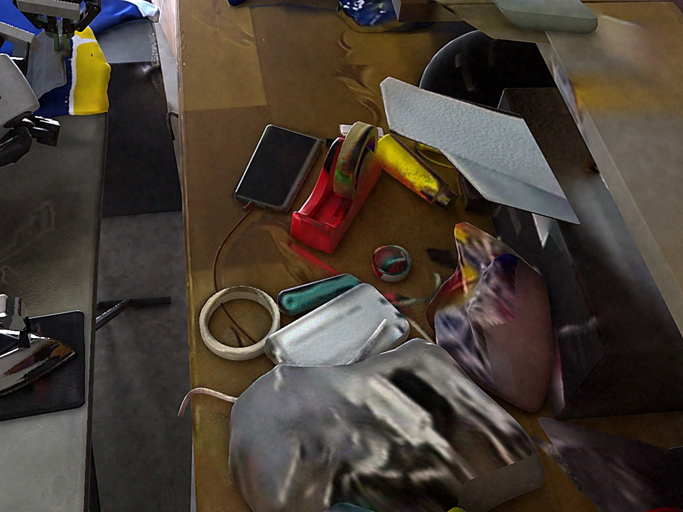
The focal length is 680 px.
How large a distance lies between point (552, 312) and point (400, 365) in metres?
0.17

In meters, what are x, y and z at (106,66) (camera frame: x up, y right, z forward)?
(0.334, -0.414, 1.194)

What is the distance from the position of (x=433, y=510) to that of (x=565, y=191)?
0.36 m

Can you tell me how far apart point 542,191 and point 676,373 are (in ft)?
0.72

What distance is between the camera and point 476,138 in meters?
0.72

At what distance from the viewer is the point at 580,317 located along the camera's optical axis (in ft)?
2.16

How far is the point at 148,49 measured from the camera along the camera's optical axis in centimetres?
159.0

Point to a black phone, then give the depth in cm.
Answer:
[284, 154], 92.2 cm

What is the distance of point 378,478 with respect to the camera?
610 mm

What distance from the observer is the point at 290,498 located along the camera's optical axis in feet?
2.06

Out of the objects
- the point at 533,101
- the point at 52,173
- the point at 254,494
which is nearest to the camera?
the point at 254,494

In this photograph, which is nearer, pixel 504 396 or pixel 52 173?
pixel 504 396

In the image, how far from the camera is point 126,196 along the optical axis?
74.65 inches

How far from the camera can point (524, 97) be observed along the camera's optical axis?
81.7 centimetres

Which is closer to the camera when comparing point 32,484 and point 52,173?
point 32,484

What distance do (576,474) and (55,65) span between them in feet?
3.23

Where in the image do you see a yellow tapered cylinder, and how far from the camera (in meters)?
(396, 157), 0.896 meters

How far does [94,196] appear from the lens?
1.01 m

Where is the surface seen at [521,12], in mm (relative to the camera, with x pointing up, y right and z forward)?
(263, 194, 732)
